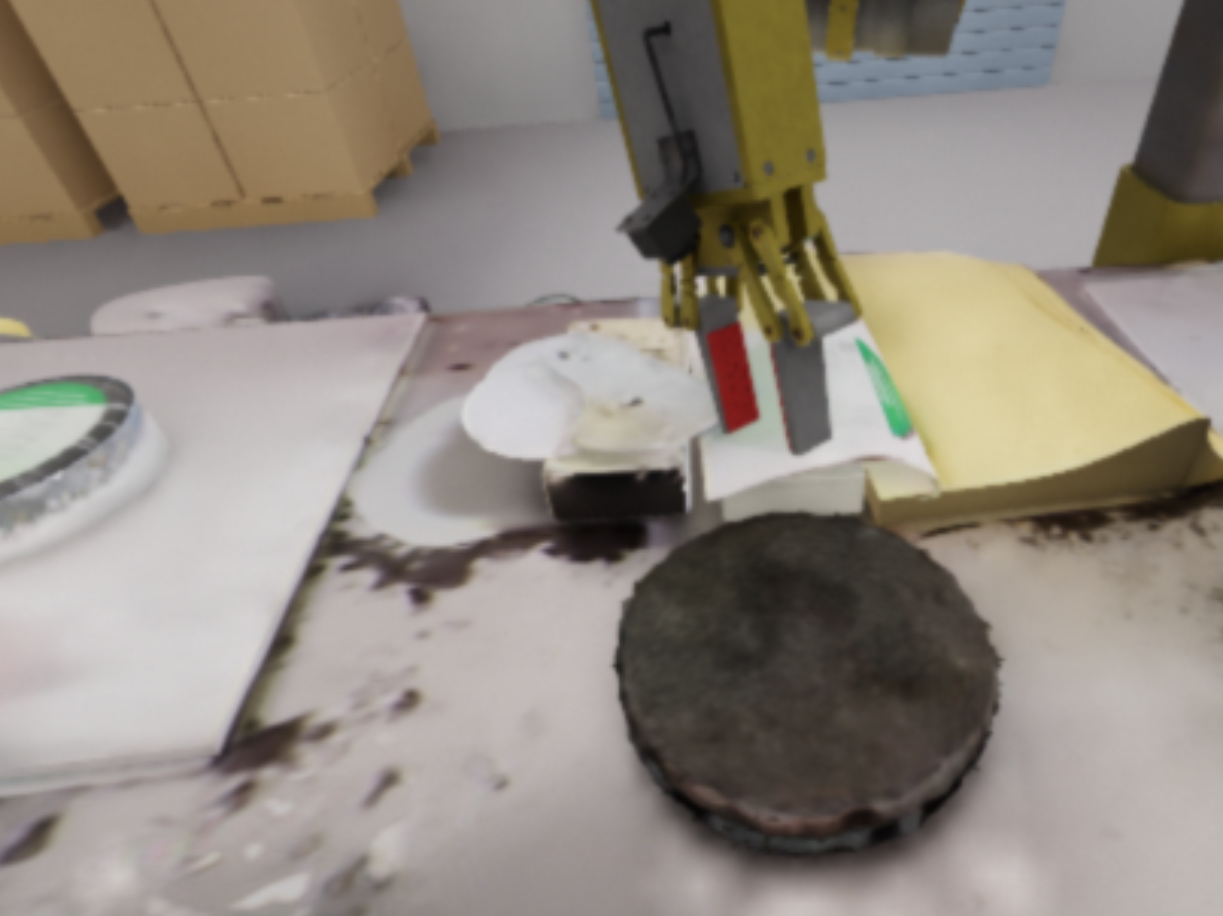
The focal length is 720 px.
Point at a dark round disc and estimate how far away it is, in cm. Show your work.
Pixel: (833, 708)
Edges: (625, 714), (989, 632)
Apparent size = √((989 - 625)² + (714 - 632)²) = 373 px
Physical size ≈ 19.8 cm
Depth = focal length · physical size / apparent size = 720 · 19.8 / 373 = 38.2 cm
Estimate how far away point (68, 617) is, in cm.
47.8
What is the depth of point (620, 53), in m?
0.316
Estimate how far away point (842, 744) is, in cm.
34.6
